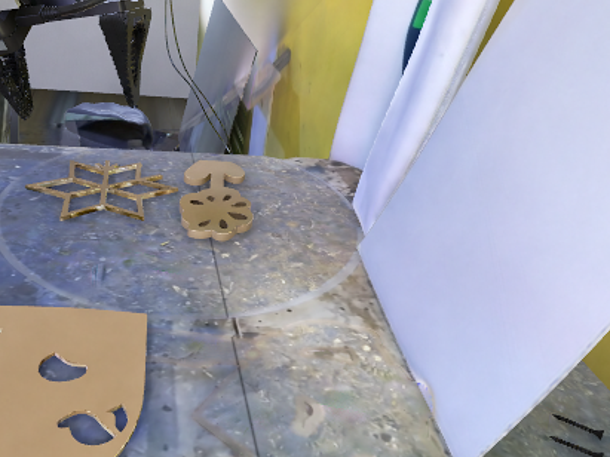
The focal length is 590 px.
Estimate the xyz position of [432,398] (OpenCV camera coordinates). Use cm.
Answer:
(9.5, 12.6, 44.1)

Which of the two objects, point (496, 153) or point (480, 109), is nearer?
point (496, 153)

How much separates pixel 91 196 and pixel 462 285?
0.41 meters

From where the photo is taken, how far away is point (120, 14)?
1.397 feet

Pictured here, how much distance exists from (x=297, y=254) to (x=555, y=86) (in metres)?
0.28

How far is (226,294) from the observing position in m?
0.52

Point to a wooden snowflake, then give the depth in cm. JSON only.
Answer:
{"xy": [107, 168], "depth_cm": 69.7}

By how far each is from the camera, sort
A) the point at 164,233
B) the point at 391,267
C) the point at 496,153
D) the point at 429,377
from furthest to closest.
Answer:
1. the point at 164,233
2. the point at 391,267
3. the point at 496,153
4. the point at 429,377

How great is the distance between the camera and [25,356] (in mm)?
416

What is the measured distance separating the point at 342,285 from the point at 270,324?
9.7 centimetres

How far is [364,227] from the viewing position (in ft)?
2.17

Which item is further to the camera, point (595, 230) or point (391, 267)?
point (391, 267)

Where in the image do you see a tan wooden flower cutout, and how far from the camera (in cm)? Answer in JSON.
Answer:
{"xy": [198, 215], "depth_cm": 62.1}

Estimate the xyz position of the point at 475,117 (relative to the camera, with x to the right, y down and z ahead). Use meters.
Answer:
(0.151, -0.098, 0.523)

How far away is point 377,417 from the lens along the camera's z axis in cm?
42.4

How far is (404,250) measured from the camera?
55.0 cm

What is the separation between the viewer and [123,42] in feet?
1.44

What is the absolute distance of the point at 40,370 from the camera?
0.41m

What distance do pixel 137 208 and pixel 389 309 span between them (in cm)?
29.1
